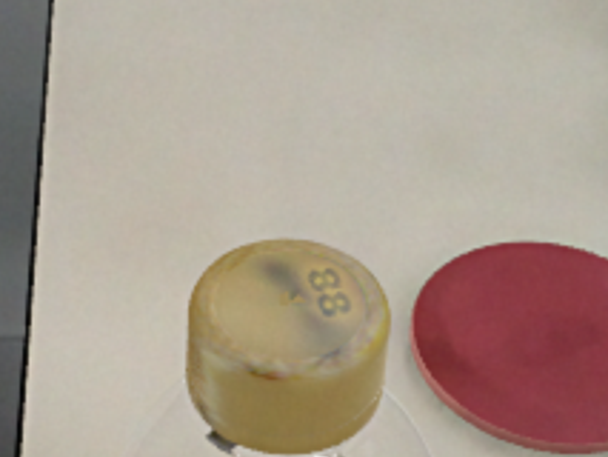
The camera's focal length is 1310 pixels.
**Question:** Does the red round coaster located at (483,327) sit beyond the 60 cm mark from the camera? (Y/N)
**Answer:** N

**Question:** Please report the distance between the lens and the spot at (506,398). Use cm.
**Answer:** About 40.7 cm

**Question:** Camera-to-spot at (538,429) range (cm)?
**Answer:** About 39.8 cm

